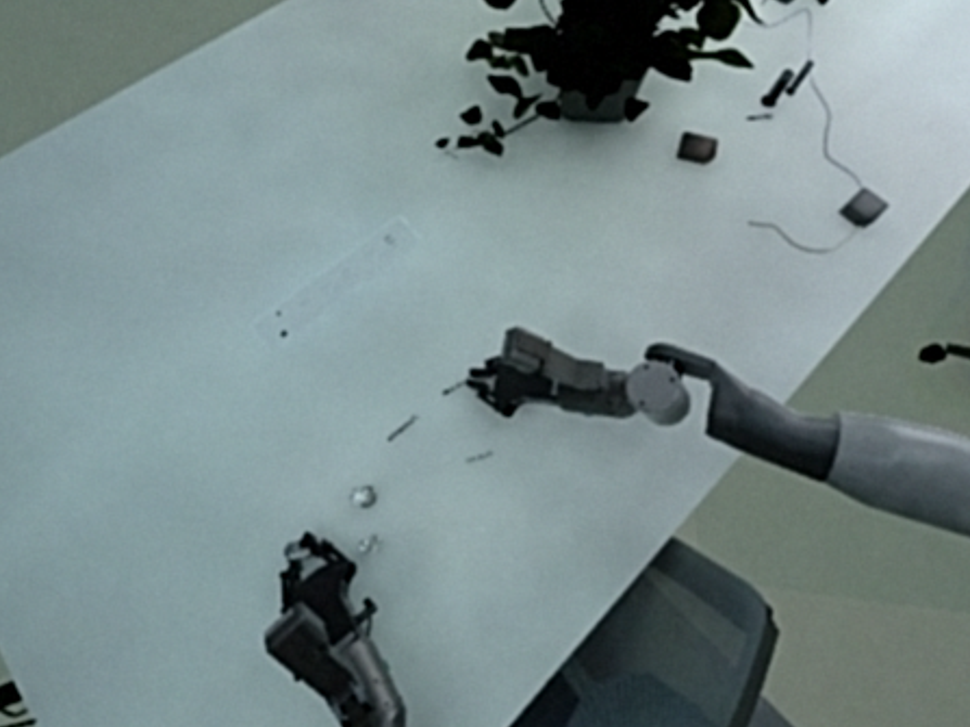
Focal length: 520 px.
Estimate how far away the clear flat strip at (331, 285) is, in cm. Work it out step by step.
Physical span ≈ 28.8 cm
Edges: (260, 339), (410, 227)
Span in the image = √((410 - 260)² + (339 - 227)²) = 187 px
Distance from the camera = focal length × physical span / span in the image = 520 × 28.8 / 187 = 80.1 cm
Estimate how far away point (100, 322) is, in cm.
79.2
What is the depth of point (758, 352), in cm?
79.5
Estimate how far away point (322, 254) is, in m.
0.843
